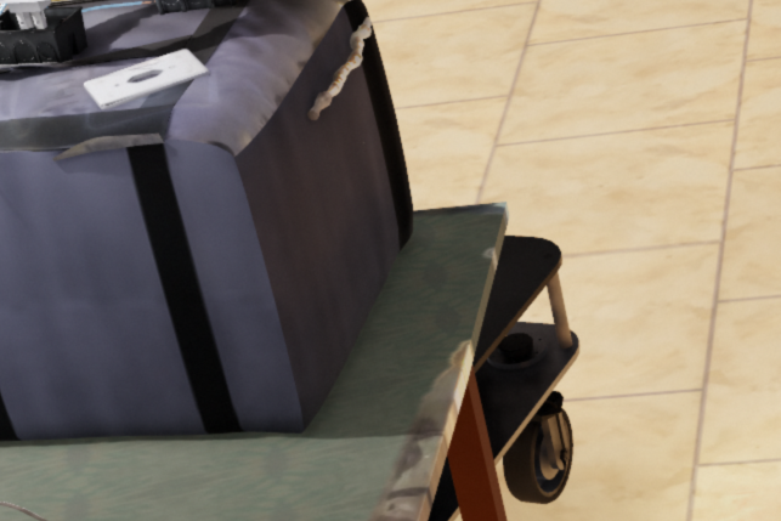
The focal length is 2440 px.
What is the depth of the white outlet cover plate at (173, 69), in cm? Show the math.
Actual size: about 11.9 cm
Edges: (92, 97), (199, 60)
Apparent size = sqrt((199 - 92)^2 + (97 - 60)^2) = 113 px
Distance = focal length * actual size / apparent size = 2440 * 11.9 / 113 = 257.0 cm
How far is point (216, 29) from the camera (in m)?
2.64
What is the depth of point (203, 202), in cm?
244.4
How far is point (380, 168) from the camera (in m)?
2.80
